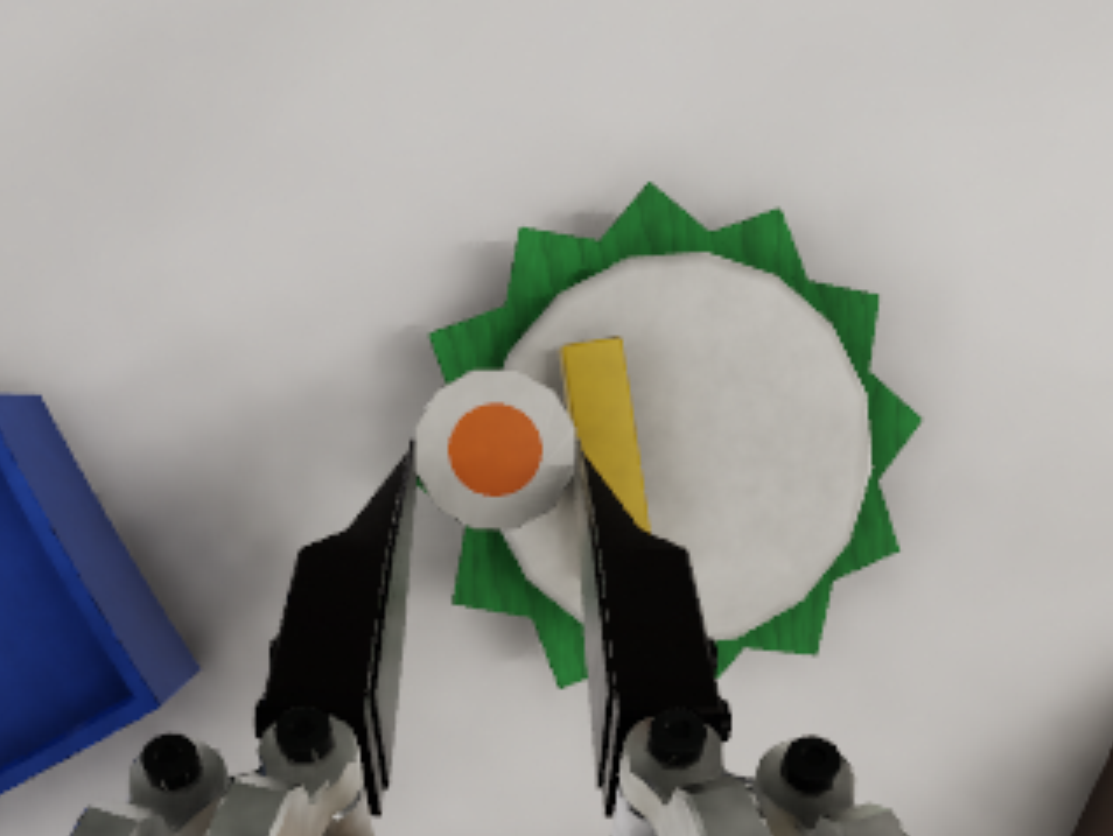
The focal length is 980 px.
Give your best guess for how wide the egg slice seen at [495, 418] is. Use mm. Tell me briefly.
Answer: Width-wise, the egg slice seen at [495, 418] comes in at 23 millimeters.
